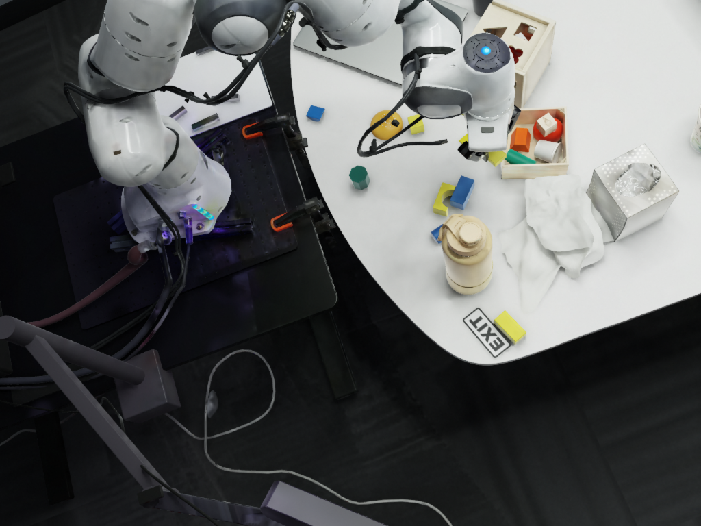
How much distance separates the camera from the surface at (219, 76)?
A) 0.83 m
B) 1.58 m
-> B
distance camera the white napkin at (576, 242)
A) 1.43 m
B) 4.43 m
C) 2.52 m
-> A
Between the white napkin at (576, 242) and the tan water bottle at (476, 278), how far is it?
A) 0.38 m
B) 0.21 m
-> B
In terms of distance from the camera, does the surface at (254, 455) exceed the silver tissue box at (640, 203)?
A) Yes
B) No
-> A
